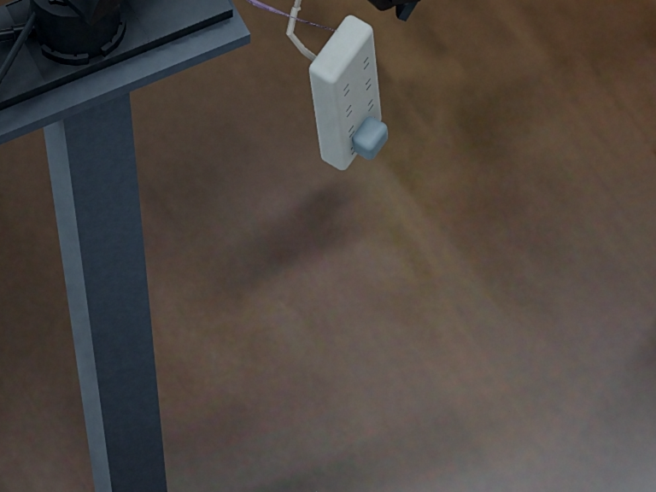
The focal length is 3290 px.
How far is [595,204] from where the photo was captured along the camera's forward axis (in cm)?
335.2

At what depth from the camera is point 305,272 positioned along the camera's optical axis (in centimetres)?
331.4

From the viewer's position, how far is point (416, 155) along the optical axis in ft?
11.082

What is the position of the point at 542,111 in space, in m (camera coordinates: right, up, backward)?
(0.222, 0.139, -3.403)

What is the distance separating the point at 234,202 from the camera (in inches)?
131.93

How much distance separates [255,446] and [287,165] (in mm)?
318

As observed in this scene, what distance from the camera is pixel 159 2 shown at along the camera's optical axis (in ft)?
7.643

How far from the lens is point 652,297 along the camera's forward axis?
10.831ft

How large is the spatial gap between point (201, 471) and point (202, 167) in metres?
0.341

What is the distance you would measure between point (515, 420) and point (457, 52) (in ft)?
1.401

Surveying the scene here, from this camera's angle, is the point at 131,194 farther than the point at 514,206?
No

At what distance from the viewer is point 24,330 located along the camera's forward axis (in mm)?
3281

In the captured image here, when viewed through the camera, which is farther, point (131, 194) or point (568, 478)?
point (568, 478)

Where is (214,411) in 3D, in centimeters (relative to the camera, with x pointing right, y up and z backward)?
(-11.2, -16.3, -324.0)

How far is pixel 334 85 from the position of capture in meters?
3.082

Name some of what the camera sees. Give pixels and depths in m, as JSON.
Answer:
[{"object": "white power strip", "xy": [354, 82], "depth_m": 3.128}]

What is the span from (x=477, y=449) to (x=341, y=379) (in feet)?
0.504
